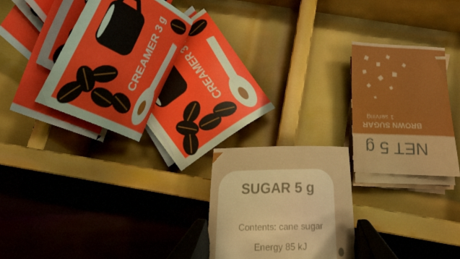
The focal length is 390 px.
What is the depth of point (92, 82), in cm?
16.0
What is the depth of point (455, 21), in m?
0.212
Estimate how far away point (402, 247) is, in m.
0.205
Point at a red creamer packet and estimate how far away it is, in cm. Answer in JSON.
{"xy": [105, 85], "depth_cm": 16.4}
